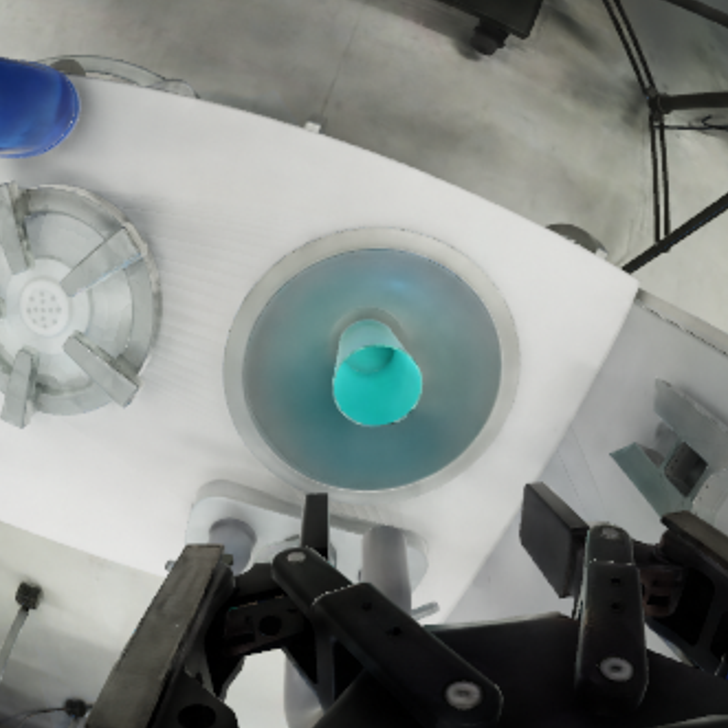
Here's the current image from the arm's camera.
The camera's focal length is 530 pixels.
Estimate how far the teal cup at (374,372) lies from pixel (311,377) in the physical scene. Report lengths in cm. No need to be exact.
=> 4 cm
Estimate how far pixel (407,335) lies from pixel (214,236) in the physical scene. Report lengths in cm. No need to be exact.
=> 14 cm
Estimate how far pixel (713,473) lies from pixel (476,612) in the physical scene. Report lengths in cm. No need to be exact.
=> 21 cm
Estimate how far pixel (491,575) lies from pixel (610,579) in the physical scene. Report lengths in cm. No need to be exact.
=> 26 cm
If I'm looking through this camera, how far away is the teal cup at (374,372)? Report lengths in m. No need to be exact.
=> 0.35 m
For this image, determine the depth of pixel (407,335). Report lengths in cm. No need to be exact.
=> 34 cm
